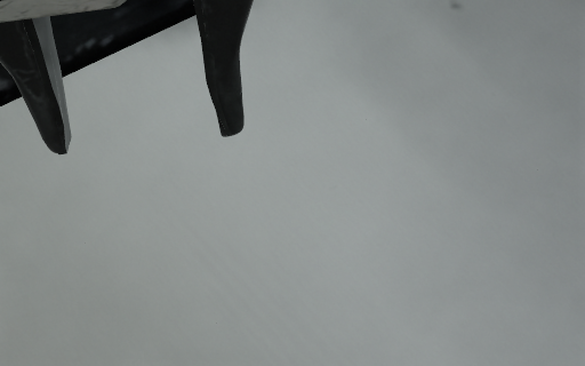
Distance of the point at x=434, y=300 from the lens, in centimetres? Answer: Somewhere near 66.5 centimetres.
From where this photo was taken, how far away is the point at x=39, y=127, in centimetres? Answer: About 52.2 centimetres.
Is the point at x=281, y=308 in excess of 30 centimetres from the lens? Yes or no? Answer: yes
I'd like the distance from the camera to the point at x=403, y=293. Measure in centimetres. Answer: Approximately 66.6 centimetres.
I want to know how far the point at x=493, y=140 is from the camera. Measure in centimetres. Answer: The point at x=493, y=140 sits about 71.2 centimetres away.
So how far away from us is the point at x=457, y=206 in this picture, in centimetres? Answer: I'd estimate 69.2 centimetres.
